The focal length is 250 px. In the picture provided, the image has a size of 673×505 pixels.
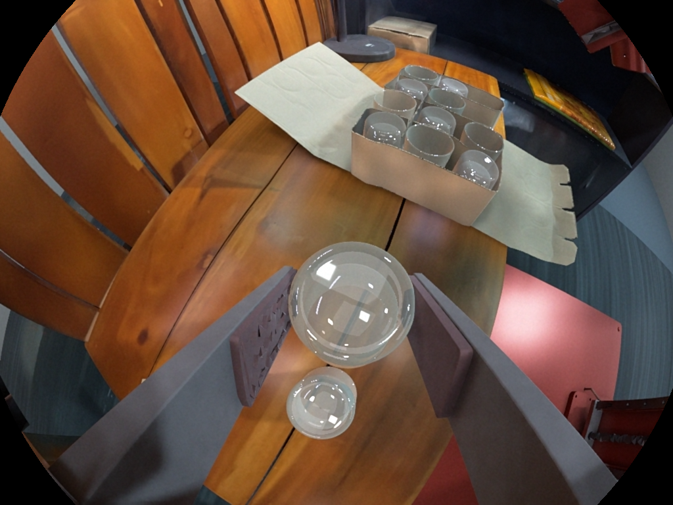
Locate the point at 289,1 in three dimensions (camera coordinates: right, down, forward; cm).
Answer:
(-9.0, -48.2, 30.1)

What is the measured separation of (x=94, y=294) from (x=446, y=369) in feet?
1.213

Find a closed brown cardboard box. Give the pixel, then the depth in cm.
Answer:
(424, 38), 42.2 cm

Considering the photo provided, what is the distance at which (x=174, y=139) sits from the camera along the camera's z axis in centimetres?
25.7

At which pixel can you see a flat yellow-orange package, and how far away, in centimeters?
(548,94), 40.3 centimeters

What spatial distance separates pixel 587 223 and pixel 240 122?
4.494 ft

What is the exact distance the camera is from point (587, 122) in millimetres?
365

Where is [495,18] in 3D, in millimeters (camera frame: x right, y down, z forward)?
(525, -770, 439)

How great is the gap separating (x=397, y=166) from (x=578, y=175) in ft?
2.652

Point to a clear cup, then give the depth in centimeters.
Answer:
(336, 285), 8.0 centimeters

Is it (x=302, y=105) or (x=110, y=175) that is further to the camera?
(x=302, y=105)

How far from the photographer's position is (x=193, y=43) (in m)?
0.208

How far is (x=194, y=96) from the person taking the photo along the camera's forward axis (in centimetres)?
25.6

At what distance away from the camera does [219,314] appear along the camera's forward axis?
8.63 inches

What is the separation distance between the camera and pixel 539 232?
23.9 cm

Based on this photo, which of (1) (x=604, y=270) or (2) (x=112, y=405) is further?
(1) (x=604, y=270)

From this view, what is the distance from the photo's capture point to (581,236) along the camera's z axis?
71.0 centimetres

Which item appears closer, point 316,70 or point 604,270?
point 316,70

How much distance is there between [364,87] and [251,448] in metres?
0.486

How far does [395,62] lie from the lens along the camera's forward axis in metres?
0.421

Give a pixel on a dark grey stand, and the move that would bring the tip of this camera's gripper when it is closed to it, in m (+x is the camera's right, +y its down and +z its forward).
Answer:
(365, 43), offset (0.060, -0.490, 0.330)
